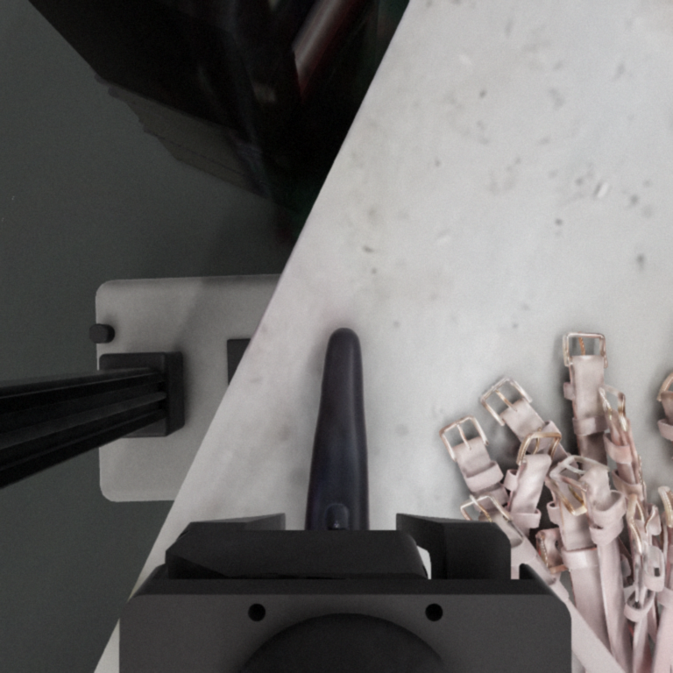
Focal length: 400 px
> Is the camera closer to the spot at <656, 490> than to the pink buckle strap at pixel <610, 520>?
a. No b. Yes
a. No
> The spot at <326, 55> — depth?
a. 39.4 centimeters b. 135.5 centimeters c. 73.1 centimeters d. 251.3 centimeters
c. 73.1 centimeters
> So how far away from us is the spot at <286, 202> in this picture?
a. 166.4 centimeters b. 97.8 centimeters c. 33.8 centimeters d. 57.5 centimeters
b. 97.8 centimeters
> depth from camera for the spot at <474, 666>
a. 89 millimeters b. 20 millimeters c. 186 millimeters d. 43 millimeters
a. 89 millimeters
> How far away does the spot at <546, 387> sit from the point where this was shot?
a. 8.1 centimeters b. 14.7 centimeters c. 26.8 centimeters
c. 26.8 centimeters
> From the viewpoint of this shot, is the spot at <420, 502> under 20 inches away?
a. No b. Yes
b. Yes
